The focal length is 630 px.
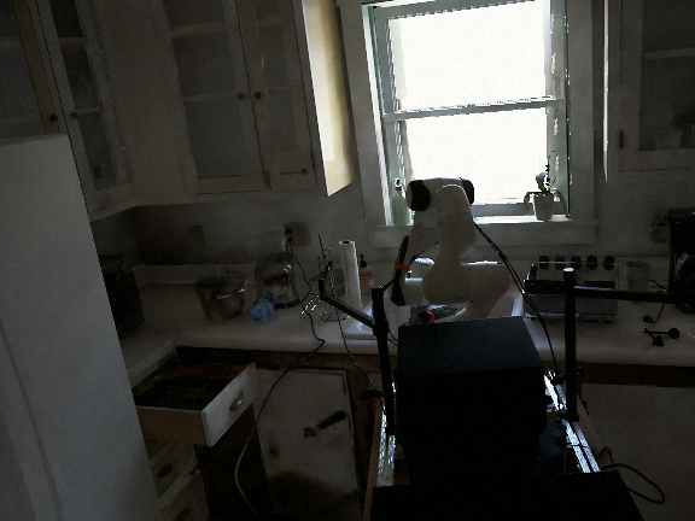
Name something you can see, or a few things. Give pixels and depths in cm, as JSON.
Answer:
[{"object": "black box", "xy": [490, 364], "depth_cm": 132.5}]

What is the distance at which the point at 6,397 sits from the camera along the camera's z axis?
1.549 meters

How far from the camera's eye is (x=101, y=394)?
1910 mm

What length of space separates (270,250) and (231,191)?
0.490 m

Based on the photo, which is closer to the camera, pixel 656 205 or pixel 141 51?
pixel 656 205

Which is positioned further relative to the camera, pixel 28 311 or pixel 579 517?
pixel 28 311

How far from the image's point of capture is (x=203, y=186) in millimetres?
2577

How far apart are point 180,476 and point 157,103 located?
1.471m

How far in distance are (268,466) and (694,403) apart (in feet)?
5.145

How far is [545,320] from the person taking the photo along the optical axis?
7.181ft

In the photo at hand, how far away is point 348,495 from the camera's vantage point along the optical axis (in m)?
2.420

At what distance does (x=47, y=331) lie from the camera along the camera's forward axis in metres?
1.729

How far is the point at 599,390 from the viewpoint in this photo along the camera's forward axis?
1972 millimetres

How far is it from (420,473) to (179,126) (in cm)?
170.7

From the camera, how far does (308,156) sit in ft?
7.831

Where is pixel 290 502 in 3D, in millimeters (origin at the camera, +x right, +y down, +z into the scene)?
(-228, 968, 2552)

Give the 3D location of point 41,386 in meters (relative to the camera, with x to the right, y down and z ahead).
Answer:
(-0.798, 0.330, 1.709)

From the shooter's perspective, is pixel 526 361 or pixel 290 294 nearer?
pixel 526 361
